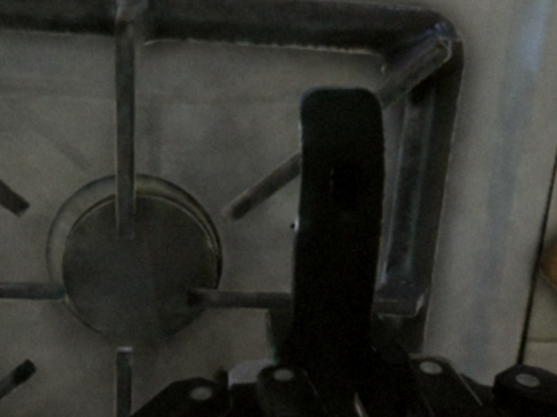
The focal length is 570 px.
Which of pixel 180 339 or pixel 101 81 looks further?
pixel 180 339

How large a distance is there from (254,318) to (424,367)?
17.1 cm

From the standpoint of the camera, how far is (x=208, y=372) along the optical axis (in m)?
0.29

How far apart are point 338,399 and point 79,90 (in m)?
0.18

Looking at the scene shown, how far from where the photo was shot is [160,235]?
0.791 ft

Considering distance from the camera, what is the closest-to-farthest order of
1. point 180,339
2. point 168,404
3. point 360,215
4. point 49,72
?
point 168,404, point 360,215, point 49,72, point 180,339

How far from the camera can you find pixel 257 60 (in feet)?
0.81

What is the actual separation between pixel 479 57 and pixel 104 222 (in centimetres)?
17.1

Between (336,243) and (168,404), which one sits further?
(336,243)

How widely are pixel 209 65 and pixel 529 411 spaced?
0.610ft

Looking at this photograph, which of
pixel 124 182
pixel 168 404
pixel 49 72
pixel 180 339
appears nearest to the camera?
pixel 168 404

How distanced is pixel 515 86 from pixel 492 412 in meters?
0.18

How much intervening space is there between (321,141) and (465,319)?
0.17m

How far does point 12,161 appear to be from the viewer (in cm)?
25.8

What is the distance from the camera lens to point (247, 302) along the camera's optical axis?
225 mm

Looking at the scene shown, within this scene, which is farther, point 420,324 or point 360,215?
point 420,324

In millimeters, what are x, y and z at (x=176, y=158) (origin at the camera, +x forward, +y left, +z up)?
(266, 49, 24)

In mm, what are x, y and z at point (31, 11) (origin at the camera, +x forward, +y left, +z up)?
(209, 94, 74)

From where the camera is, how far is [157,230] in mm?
240

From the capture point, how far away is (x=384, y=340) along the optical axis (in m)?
0.15

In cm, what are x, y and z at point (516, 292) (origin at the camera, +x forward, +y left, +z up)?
(26.3, -10.6, -3.8)

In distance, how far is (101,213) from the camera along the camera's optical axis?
0.24 meters

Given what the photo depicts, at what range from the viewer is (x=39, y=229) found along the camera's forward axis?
0.27 meters
